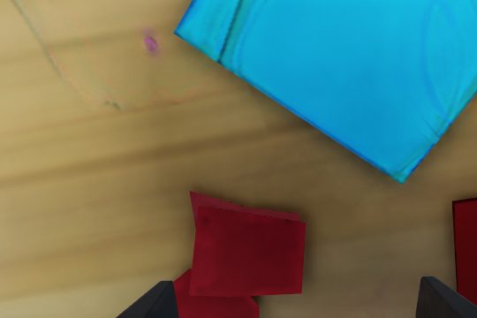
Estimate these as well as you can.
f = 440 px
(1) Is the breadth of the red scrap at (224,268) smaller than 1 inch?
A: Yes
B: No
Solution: B
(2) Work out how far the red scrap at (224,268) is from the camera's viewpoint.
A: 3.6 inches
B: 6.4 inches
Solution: B
